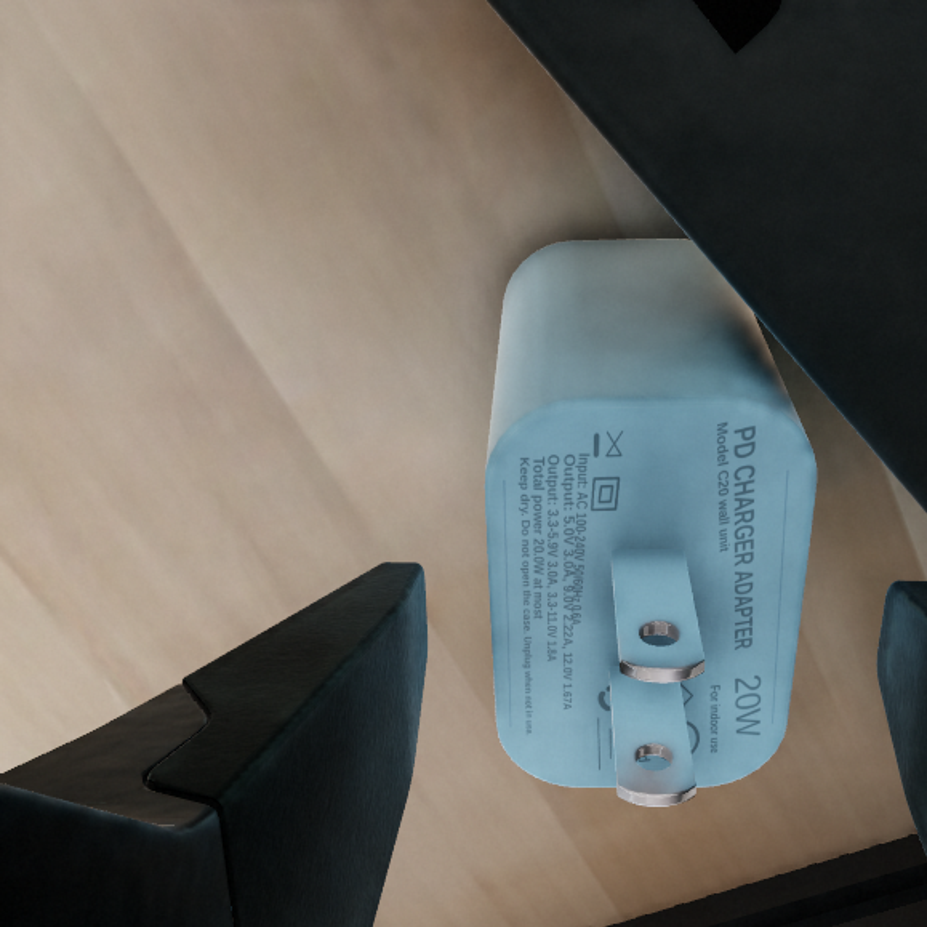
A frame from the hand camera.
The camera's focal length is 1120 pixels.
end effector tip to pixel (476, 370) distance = 4.2 cm
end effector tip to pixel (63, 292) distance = 8.0 cm
